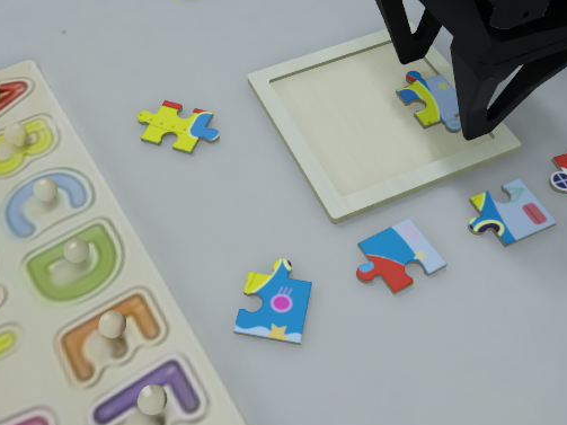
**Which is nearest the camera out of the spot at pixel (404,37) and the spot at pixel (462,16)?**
The spot at pixel (462,16).

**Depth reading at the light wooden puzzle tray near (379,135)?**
29.9 cm.

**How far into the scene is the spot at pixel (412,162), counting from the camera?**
28.9 cm.

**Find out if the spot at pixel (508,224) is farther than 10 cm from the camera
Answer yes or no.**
Yes.

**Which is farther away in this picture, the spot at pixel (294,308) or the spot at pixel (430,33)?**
The spot at pixel (430,33).

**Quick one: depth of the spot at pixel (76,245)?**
24.9 cm.

